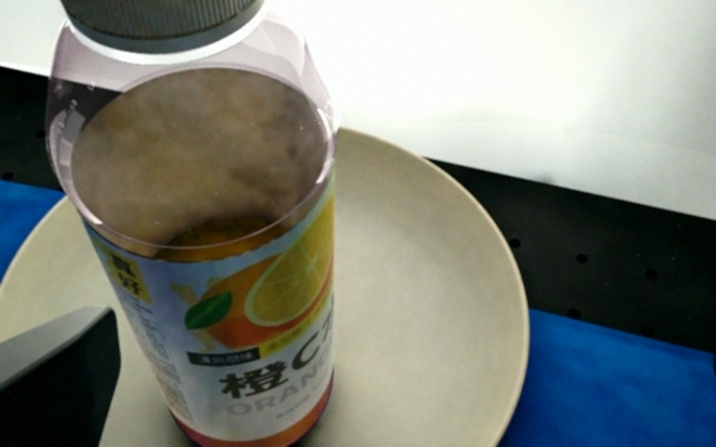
Query: Find out if pixel (688, 379) is farther than 60 centimeters from the camera
Result: no
Query: What's the 3D distance pixel (556, 377) to pixel (688, 379), in centimetres? Number only.
Result: 5.2
Query: Where along the depth axis is pixel (158, 362), counting from the camera, in centimetres? Number only.
Result: 22.3
Query: distance from pixel (430, 365) to pixel (620, 435), in centimetres? Number only.
Result: 7.5
Query: What depth would a depth sensor at the camera report for pixel (620, 435), in centimetres? Number only.
Result: 28.8
